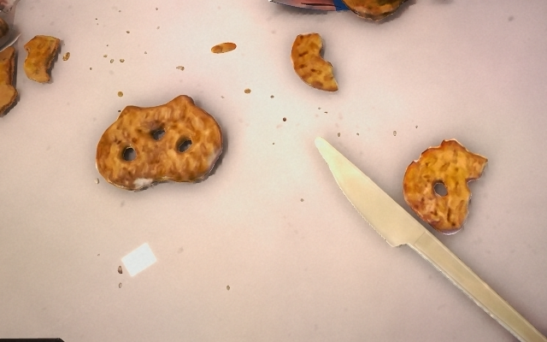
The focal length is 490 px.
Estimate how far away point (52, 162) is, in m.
0.24
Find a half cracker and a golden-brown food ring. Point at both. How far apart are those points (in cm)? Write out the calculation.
Half cracker: at (325, 79), depth ≈ 24.0 cm
Golden-brown food ring: at (425, 203), depth ≈ 22.2 cm
Offset in the image plane ≈ 7.3 cm
Depth offset = 24.0 - 22.2 = 1.8 cm
Total distance = √(offset in the image plane² + depth offset²) = √(7.3² + 1.8²) = 7.5 cm
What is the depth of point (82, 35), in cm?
25.6
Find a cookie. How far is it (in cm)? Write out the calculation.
Pixel: (196, 160)
Edges: (96, 151), (222, 133)
Span in the image = √((222 - 96)² + (151 - 133)²) = 127 px
Actual span ≈ 6.0 cm
Depth = focal length · actual span / span in the image = 490 · 6.0 / 127 = 23.1 cm
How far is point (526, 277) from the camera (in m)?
0.22
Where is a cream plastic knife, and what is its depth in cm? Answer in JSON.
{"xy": [382, 208], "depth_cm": 22.5}
